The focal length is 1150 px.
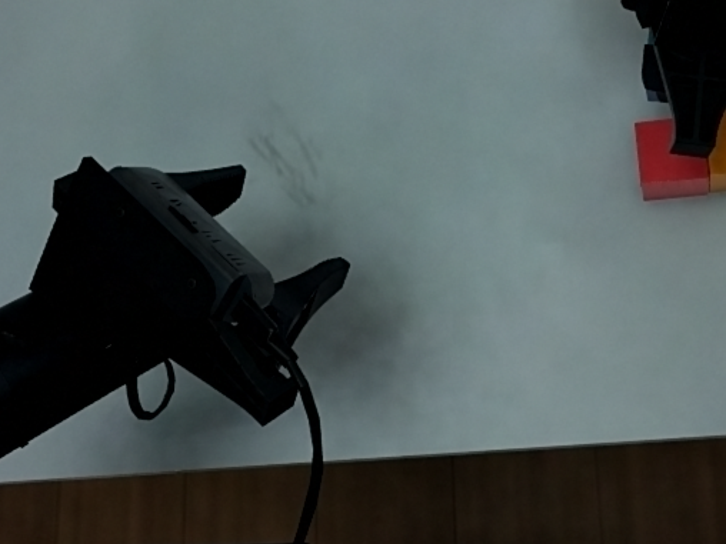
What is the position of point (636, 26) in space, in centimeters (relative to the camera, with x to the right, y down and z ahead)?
(18.2, -16.3, 74.5)

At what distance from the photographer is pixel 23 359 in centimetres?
49.1

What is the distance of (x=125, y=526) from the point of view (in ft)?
5.167

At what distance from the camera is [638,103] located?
73.5 cm

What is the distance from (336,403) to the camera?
749mm

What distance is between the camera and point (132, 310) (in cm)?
51.1

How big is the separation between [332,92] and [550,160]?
162 mm

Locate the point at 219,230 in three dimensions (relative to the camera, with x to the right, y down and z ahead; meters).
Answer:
(-0.059, -0.017, 0.478)

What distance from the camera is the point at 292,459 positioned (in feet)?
2.459

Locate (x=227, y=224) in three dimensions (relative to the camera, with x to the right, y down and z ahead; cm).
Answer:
(-9.2, -3.3, 79.5)

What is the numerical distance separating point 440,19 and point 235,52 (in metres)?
0.151

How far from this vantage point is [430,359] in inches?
29.06

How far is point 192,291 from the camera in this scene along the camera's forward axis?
0.460m

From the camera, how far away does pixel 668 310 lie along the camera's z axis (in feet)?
2.309
